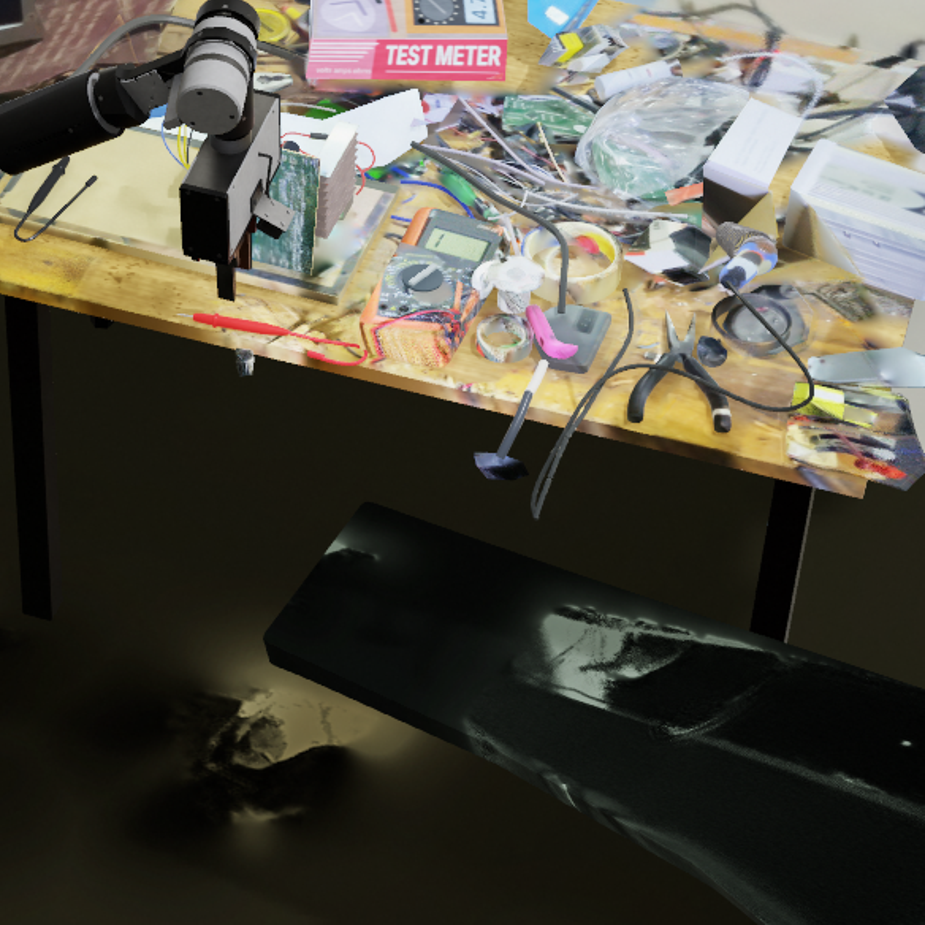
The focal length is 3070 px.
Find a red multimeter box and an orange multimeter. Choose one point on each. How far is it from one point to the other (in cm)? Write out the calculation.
Red multimeter box: at (360, 24), depth ≈ 308.1 cm
Orange multimeter: at (426, 292), depth ≈ 285.7 cm
Offset across the image ≈ 28.1 cm
Depth offset = 308.1 - 285.7 = 22.4 cm
Straight-line distance = √(offset across the image² + depth offset²) = √(28.1² + 22.4²) = 35.9 cm
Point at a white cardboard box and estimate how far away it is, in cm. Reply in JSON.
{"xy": [761, 122], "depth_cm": 293.6}
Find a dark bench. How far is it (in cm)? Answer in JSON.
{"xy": [658, 757], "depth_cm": 281.6}
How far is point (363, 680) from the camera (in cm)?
290.0
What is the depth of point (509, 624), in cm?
295.4
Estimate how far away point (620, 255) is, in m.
2.896
